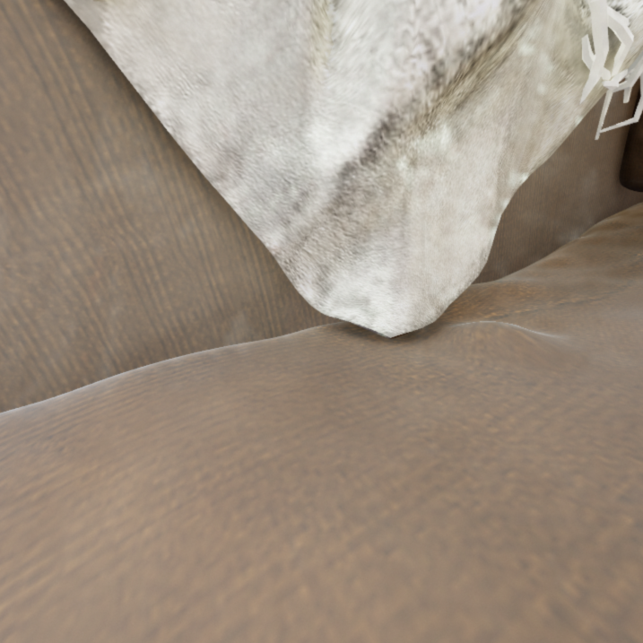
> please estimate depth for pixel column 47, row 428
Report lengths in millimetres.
88 millimeters
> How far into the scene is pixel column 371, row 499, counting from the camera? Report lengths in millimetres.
56 millimeters
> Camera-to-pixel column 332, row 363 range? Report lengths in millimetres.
102 millimeters
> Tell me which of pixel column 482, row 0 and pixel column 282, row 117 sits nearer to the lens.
Pixel column 482, row 0
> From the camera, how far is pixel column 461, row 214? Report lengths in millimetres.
126 millimeters
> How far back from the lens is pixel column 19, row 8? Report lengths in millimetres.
99 millimeters
